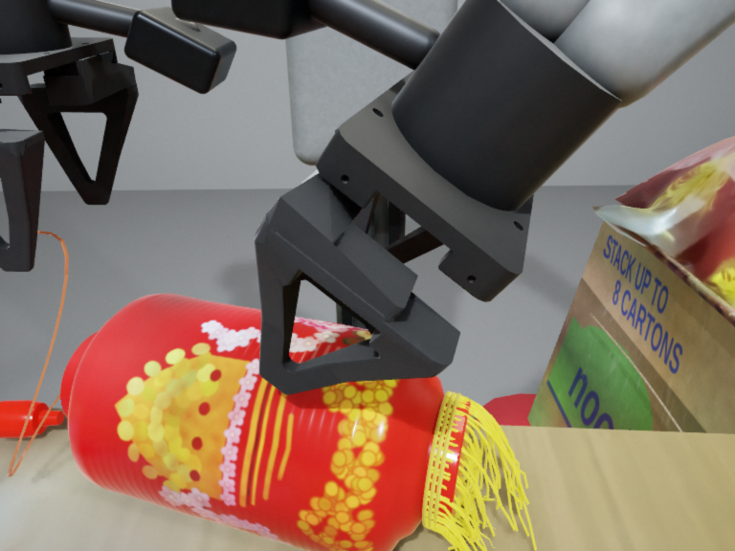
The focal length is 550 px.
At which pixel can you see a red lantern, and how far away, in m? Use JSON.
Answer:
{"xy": [204, 452], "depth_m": 0.235}

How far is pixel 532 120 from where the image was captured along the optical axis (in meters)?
0.152

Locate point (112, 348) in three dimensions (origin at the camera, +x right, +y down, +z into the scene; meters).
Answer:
(-0.120, 0.034, 0.258)

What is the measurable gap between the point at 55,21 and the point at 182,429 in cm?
20.4

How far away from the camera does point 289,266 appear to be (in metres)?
0.154

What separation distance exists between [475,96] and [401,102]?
0.094ft

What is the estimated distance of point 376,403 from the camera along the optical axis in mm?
226

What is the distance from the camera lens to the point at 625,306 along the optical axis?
0.512 m

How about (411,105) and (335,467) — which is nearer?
(411,105)

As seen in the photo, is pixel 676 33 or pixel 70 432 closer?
pixel 676 33

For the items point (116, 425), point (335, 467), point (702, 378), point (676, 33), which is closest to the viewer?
point (676, 33)

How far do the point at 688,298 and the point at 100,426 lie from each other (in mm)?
402

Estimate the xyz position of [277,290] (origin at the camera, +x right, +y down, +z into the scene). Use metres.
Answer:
(-0.028, 0.005, 0.167)

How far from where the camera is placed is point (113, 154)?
13.65 inches

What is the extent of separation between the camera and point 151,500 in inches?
10.41

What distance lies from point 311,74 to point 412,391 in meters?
0.401

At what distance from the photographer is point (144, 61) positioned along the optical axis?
25.7 cm

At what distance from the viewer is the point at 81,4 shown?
10.21 inches
